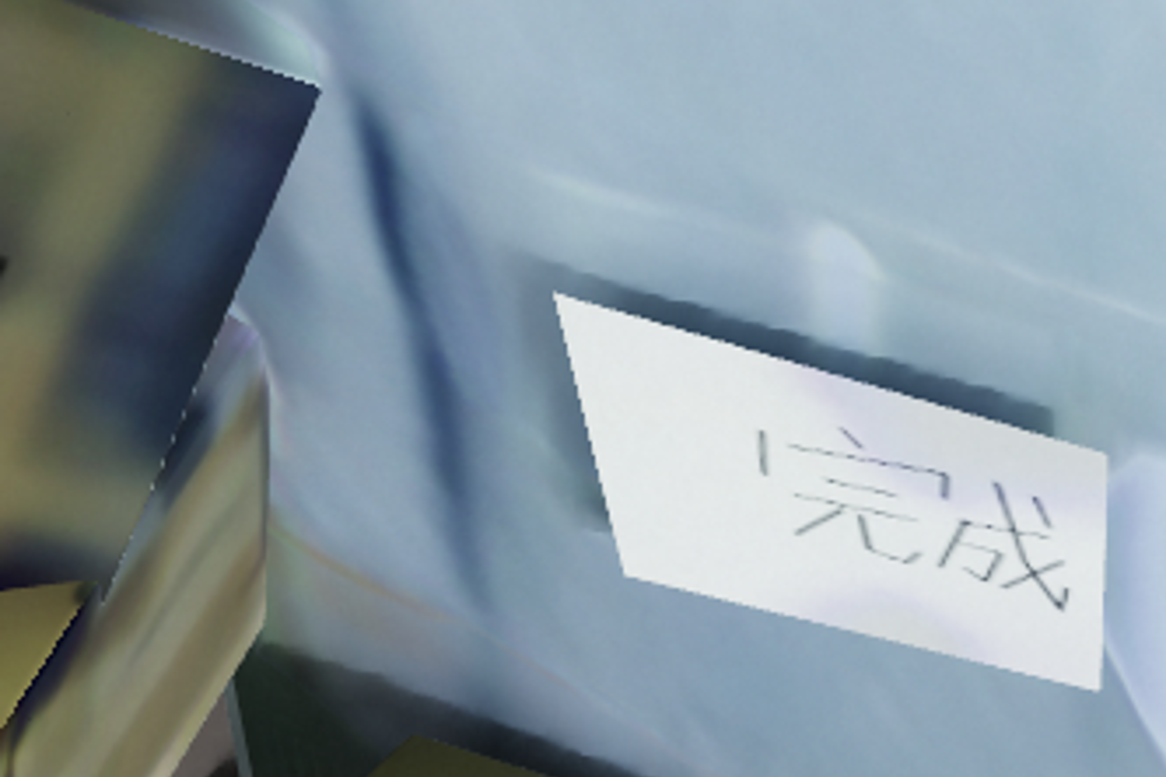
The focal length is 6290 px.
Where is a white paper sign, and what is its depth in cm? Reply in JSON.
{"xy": [719, 442], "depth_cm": 171.5}
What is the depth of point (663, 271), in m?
1.704
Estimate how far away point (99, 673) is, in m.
1.807
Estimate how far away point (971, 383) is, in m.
1.692
